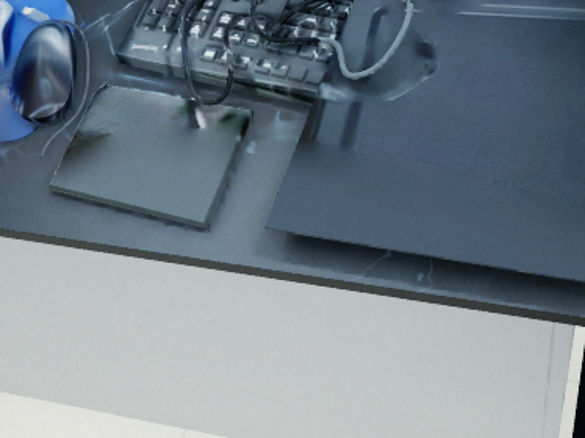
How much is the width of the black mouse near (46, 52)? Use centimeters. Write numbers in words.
Seven centimetres
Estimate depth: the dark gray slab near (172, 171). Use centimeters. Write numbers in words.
One hundred ten centimetres
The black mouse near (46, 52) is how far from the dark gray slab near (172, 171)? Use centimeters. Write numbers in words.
Twenty-one centimetres
